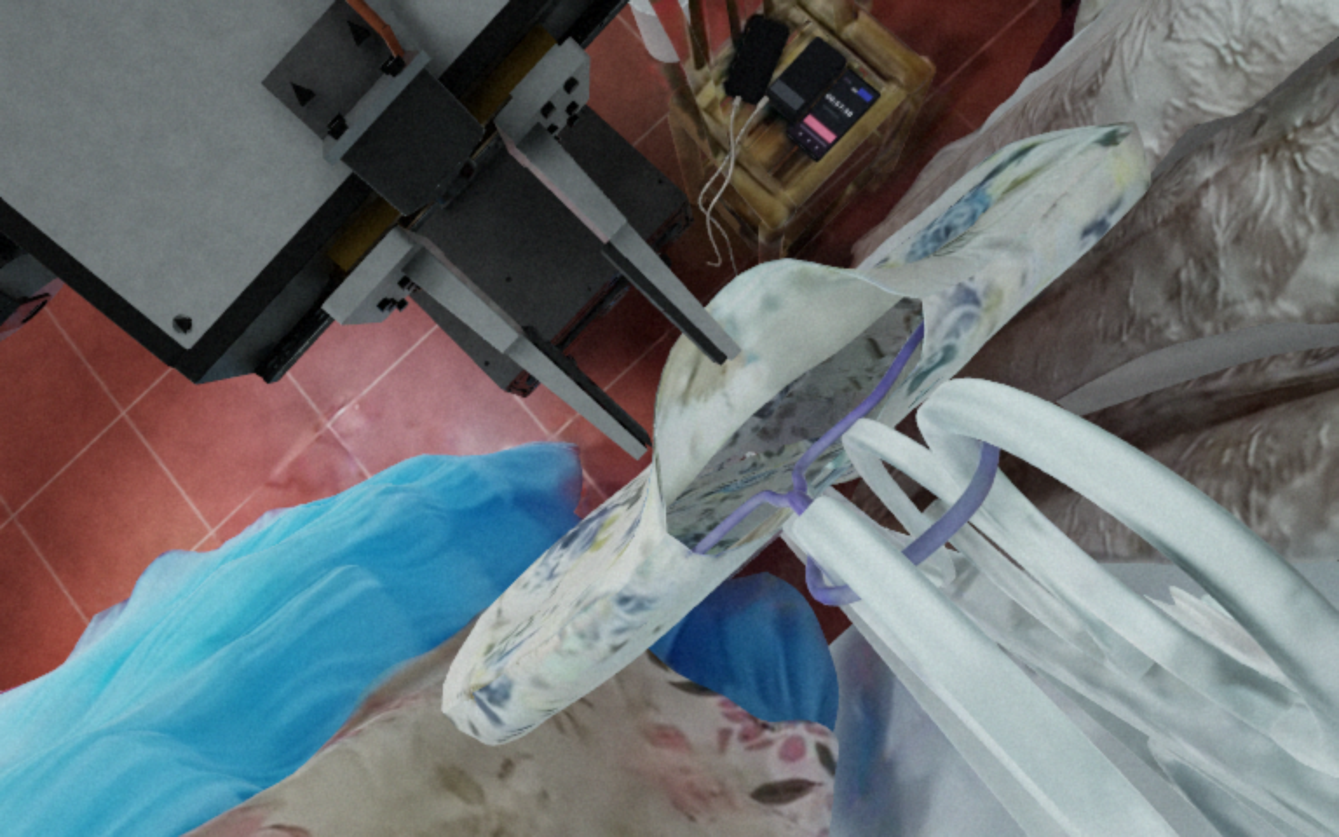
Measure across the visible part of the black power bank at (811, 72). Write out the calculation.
Real span ≈ 13.9 cm
Endpoints: (777, 109), (834, 49)
Span in the image = sqrt((834 - 777)^2 + (109 - 49)^2) = 83 px
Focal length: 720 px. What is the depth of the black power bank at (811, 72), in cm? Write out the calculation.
Depth = focal length * real span / span in the image = 720 * 13.9 / 83 = 120.6 cm
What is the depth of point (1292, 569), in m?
0.098
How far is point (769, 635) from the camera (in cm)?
93.2
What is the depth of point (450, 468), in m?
0.764
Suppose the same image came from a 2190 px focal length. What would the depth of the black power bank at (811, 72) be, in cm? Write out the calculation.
Depth = focal length * real span / span in the image = 2190 * 13.9 / 83 = 366.8 cm
